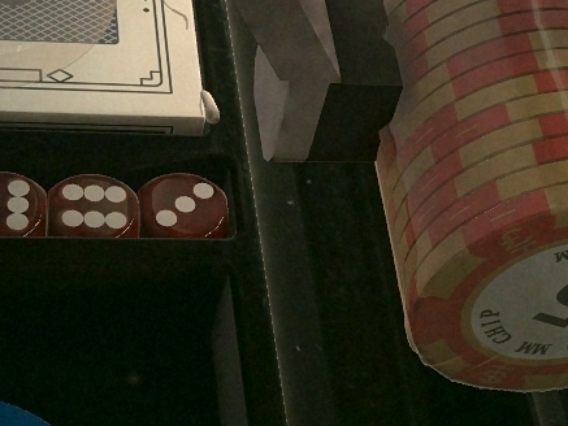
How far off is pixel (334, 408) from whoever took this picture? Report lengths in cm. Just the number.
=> 25.9
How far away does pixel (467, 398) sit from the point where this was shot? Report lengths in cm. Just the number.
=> 25.9
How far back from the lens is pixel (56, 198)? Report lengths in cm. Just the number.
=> 25.9
